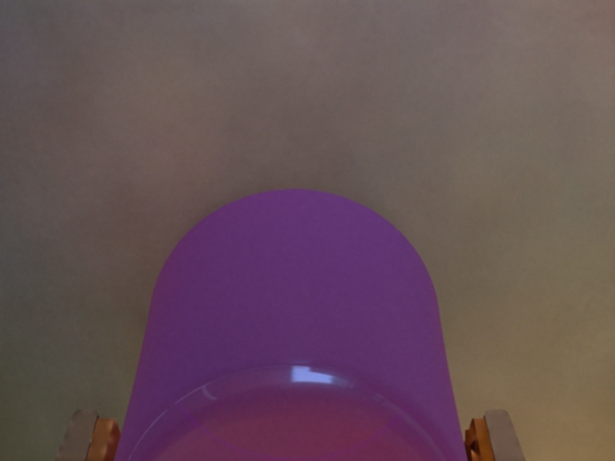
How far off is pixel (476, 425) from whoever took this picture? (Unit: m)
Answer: Around 0.114 meters
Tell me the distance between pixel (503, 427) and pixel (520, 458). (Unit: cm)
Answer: Around 0.6 centimeters
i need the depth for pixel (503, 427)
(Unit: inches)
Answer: Around 4.4 inches
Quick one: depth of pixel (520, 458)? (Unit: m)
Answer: Around 0.109 meters
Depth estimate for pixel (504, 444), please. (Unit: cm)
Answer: Around 11.1 centimeters
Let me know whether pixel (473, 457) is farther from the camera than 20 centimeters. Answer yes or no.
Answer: No
